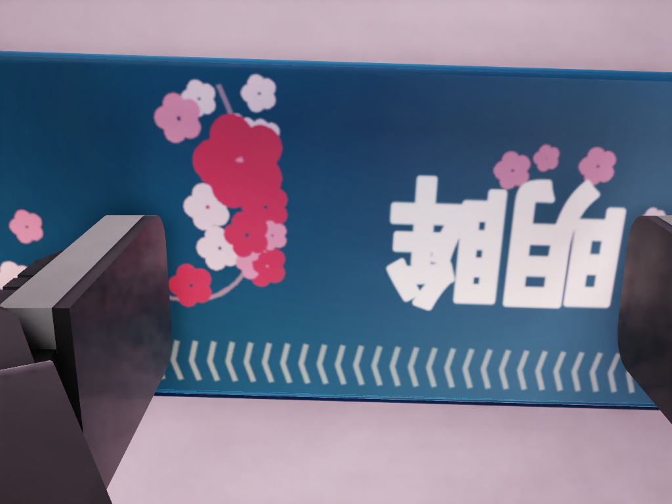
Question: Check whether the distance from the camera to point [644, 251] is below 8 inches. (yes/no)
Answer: Yes

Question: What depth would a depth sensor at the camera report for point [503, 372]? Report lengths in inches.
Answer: Roughly 5.1 inches

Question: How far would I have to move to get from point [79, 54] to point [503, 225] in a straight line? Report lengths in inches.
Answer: Roughly 2.7 inches

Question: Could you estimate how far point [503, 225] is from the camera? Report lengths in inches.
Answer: Roughly 4.8 inches

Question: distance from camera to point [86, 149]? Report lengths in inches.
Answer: Roughly 4.6 inches

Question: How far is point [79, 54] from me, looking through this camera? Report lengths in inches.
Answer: Roughly 4.5 inches

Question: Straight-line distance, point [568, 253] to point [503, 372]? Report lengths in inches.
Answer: Roughly 0.9 inches

